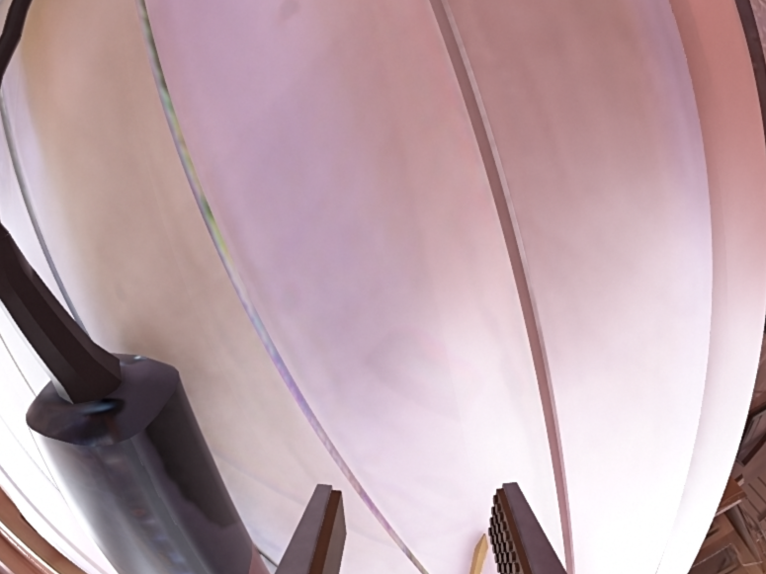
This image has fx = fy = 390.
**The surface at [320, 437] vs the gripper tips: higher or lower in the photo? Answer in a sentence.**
In the photo, the surface at [320, 437] appears higher than the gripper tips.

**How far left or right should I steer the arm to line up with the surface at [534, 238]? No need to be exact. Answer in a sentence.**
I need to move sideways to line up with the surface at [534, 238], and the move is 3 centimetres right.

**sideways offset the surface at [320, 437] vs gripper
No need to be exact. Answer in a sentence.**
For the fingers to line up with the surface at [320, 437], the hand should shift 3 centimetres left.

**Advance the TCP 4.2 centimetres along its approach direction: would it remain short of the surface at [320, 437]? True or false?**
false

